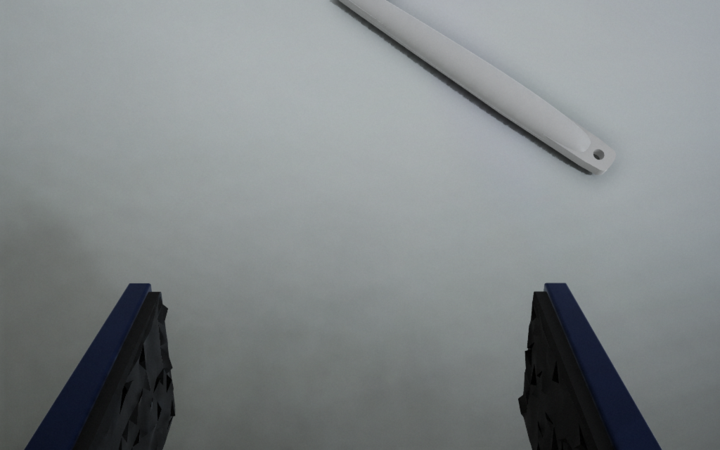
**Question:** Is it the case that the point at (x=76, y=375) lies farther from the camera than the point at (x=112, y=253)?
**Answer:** no

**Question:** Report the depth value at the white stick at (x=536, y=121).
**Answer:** 26.9 cm

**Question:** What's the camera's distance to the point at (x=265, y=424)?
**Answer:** 23.7 cm

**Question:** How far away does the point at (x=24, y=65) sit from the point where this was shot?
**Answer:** 26.6 cm

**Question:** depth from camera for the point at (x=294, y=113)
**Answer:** 27.1 cm

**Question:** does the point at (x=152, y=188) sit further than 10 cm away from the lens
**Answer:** yes

